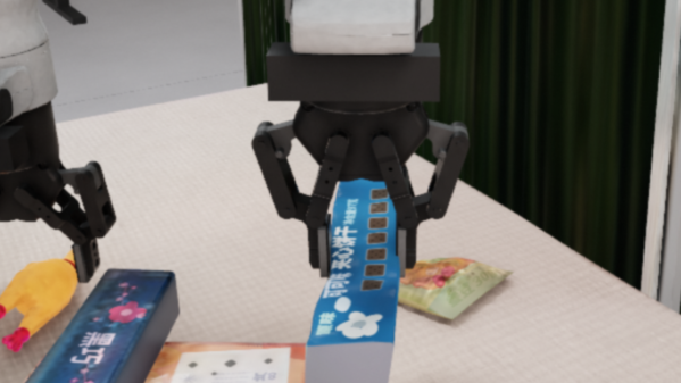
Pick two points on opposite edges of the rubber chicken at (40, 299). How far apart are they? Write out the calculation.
True size: about 4.8 cm
Edge pixels: (15, 274), (55, 315)
Apparent size = sqrt((55 - 15)^2 + (315 - 274)^2) = 57 px
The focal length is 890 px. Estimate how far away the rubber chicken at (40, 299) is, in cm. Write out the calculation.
Distance = focal length * true size / apparent size = 890 * 4.8 / 57 = 74.9 cm
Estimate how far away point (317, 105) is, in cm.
52.2
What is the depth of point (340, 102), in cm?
51.4
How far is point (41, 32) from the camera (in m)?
0.690
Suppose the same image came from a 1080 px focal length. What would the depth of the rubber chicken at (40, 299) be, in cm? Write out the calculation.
Distance = focal length * true size / apparent size = 1080 * 4.8 / 57 = 90.9 cm
